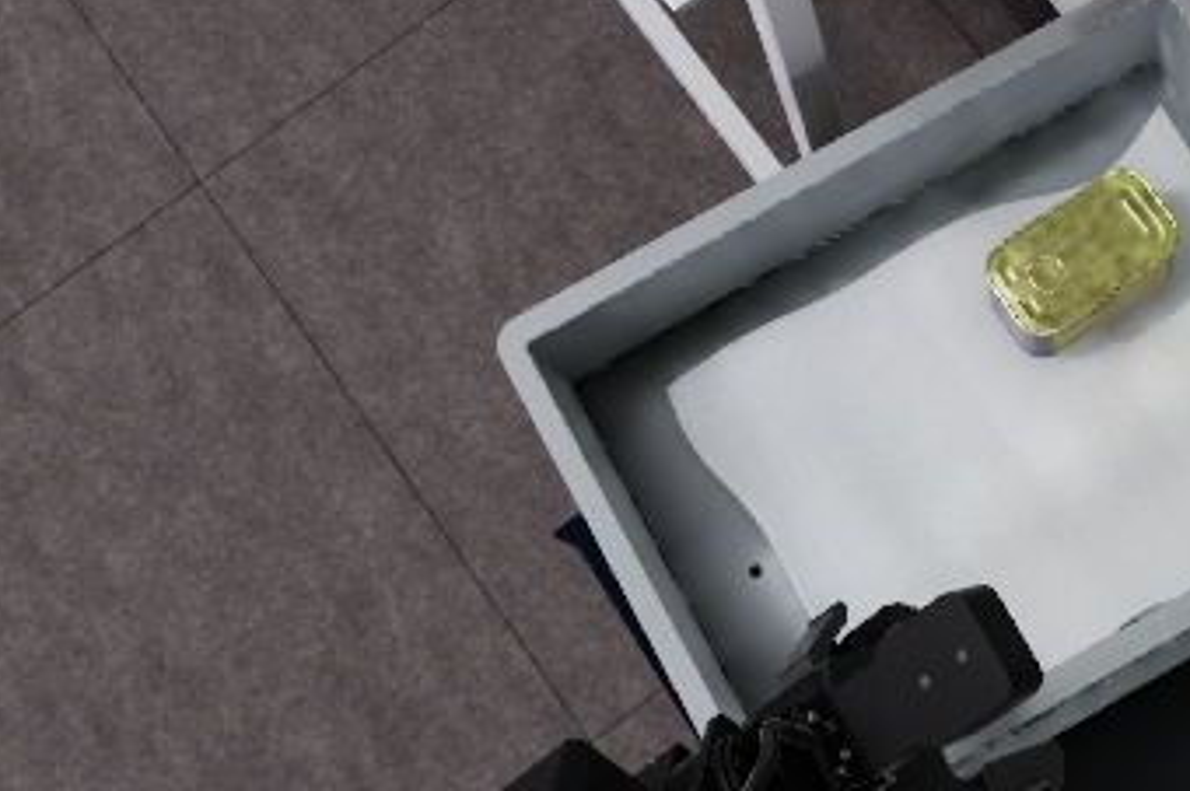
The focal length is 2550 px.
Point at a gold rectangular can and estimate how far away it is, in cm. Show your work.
Pixel: (1079, 250)
Opposite edges: (998, 318), (1168, 207)
Apparent size = sqrt((1168 - 998)^2 + (318 - 207)^2) = 203 px
Physical size: about 10.6 cm
Depth = focal length * physical size / apparent size = 2550 * 10.6 / 203 = 133.2 cm
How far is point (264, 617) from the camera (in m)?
2.087
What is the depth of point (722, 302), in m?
1.372
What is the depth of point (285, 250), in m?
2.189
